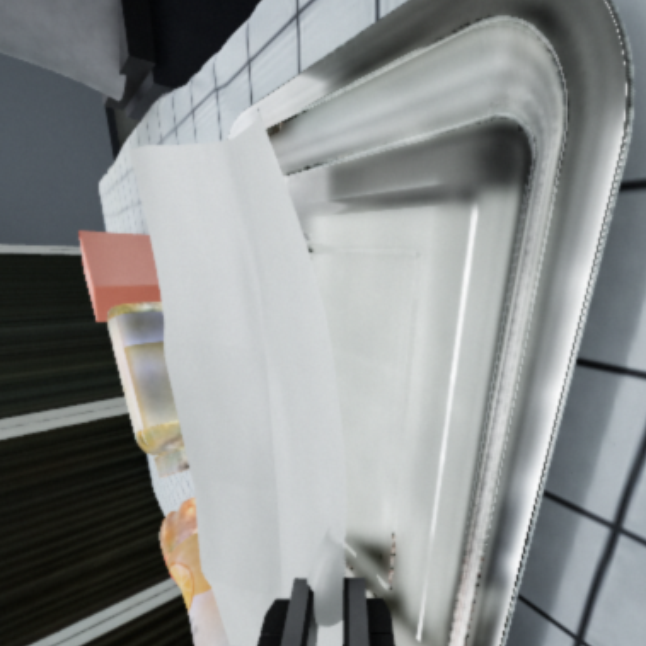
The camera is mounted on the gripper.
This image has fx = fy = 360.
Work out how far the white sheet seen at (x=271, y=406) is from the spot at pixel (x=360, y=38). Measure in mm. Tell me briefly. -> Around 108 mm.
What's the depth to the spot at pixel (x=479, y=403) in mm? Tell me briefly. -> Somewhere near 102 mm.
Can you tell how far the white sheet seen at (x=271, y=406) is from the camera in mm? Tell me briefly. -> Maybe 117 mm.
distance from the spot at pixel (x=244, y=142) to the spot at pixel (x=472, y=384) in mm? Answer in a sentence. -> That's roughly 87 mm.
